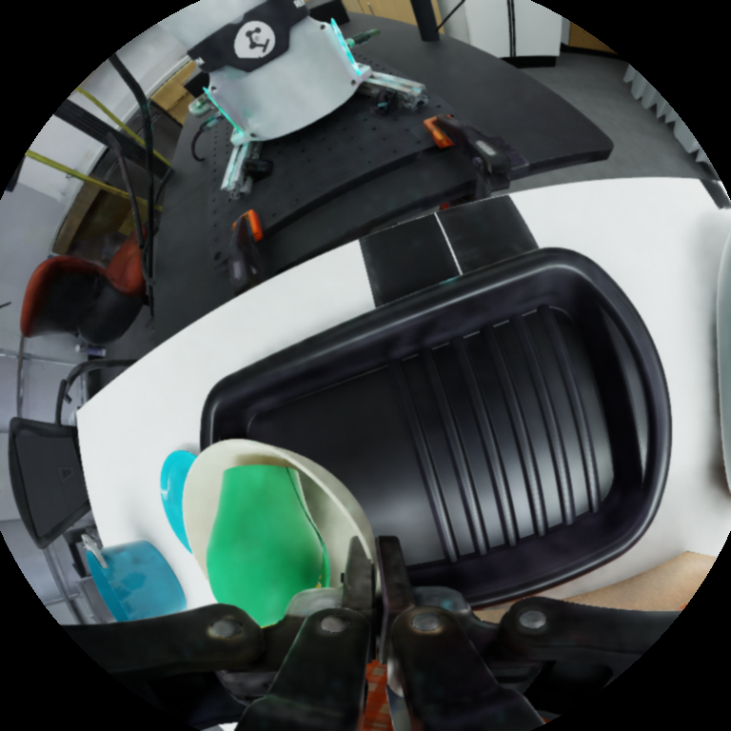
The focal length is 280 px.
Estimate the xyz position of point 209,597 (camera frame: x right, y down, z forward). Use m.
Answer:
(-0.152, 0.226, 0.171)

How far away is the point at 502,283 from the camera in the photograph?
3.97 inches

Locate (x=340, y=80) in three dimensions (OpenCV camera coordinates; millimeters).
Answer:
(-25, -285, 170)

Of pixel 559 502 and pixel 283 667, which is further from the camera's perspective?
pixel 559 502

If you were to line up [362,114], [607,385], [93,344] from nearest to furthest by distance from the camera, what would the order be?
[607,385], [362,114], [93,344]

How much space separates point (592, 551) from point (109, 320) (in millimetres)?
1394

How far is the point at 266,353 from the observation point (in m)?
0.17

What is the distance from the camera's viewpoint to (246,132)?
0.21 metres

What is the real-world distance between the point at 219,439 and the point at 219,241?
219 millimetres

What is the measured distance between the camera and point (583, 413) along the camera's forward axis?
10.6 centimetres

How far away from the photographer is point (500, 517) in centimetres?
11.5

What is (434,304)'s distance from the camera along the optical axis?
0.11 m

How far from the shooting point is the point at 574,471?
105 millimetres

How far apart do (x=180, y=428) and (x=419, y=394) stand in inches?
7.70

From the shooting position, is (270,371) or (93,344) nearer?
(270,371)

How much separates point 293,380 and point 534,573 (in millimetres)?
153

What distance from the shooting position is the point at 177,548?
0.616ft
